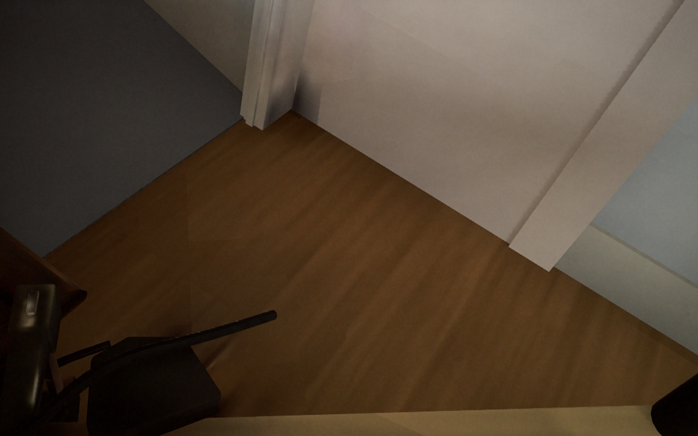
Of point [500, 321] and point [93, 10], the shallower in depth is point [500, 321].
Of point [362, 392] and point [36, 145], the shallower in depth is point [362, 392].
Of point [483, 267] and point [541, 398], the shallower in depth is point [541, 398].
